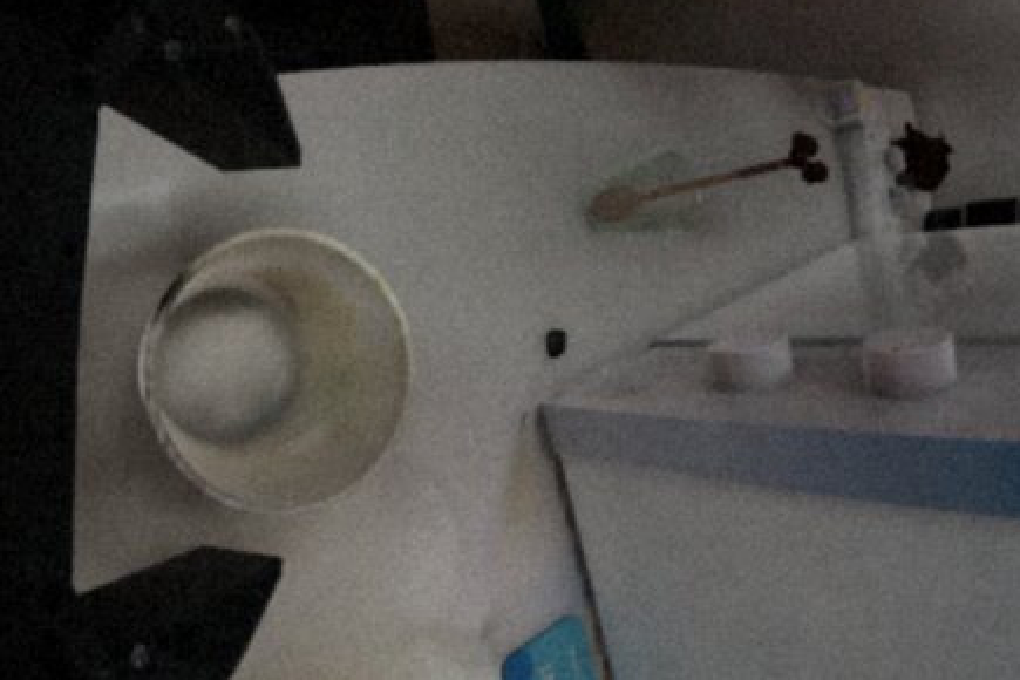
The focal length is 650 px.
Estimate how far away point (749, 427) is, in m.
0.233
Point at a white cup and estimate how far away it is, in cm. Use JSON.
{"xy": [261, 388], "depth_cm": 24.9}
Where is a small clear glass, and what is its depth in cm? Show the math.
Position in the image: (608, 200)
Endpoints: (634, 159), (638, 238)
Apparent span = sqrt((638 - 634)^2 + (238 - 159)^2) = 79 px
Real span ≈ 4.2 cm
Distance from the camera = focal length * real span / apparent span = 650 * 4.2 / 79 = 34.6 cm
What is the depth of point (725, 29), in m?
1.022
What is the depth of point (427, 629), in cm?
30.2
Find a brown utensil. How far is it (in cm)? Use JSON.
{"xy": [798, 148], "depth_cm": 30.0}
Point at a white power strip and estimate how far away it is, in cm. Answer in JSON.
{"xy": [875, 216], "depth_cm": 58.7}
